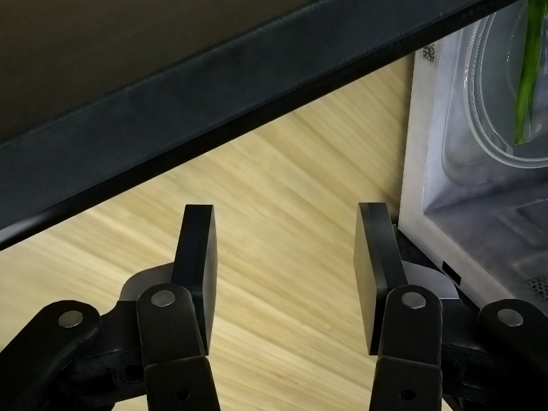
Does the camera see the surface at <134, 257> from a shorter distance than the surface at <78, 119>?
No
Does the camera see the surface at <532, 277> from a shorter distance than the surface at <160, 148>?
No
Does the camera see the surface at <418, 127> from a shorter distance than the surface at <400, 262>?
No
From where this photo was taken, how far away is the surface at <126, 174>? Round it. Use a full sentence.
As far as I can tell, the surface at <126, 174> is 19 cm from the camera.
How distant is the surface at <160, 148> from the surface at <532, 277>? Round it. Use a full sentence.
The distance separating the surface at <532, 277> and the surface at <160, 148> is roughly 38 cm.
